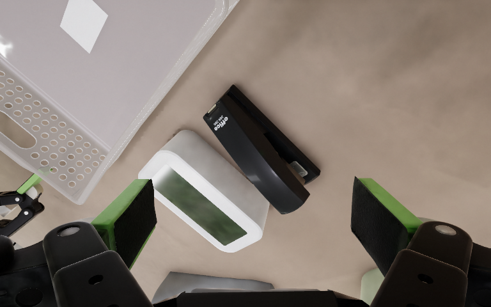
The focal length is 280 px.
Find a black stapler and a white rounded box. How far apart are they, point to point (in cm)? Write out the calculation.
Black stapler: at (258, 155), depth ≈ 23.0 cm
White rounded box: at (197, 176), depth ≈ 26.8 cm
Offset across the image ≈ 6.1 cm
Depth offset = 26.8 - 23.0 = 3.8 cm
Distance = sqrt(offset across the image^2 + depth offset^2) = sqrt(6.1^2 + 3.8^2) = 7.2 cm
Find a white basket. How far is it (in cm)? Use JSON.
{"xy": [123, 84], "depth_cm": 28.8}
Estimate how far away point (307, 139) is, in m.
0.261
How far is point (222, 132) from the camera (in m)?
0.239
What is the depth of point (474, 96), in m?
0.200
